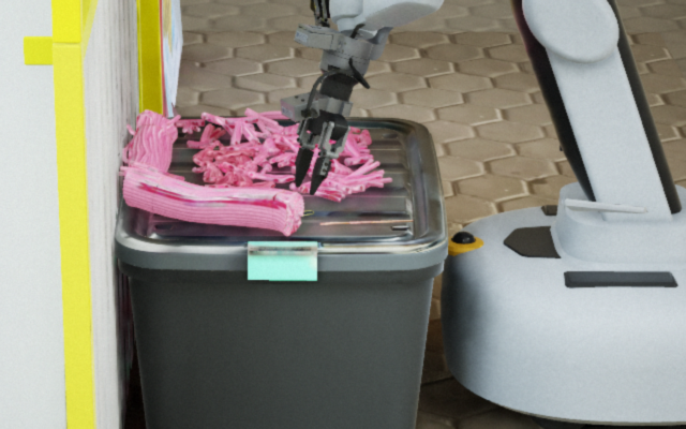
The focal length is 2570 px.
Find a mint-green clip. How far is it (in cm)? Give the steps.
Location: (304, 262)
Endpoints: (247, 260), (317, 260)
Size in pixels = 317 - 247 = 70 px
Real size ≈ 10.3 cm
Depth = focal length · real size / size in pixels = 2570 · 10.3 / 70 = 378.2 cm
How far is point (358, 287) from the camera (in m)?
3.887
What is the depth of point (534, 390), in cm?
408.9
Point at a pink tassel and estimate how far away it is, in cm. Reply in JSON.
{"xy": [209, 135], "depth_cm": 435.4}
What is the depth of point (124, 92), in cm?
423.8
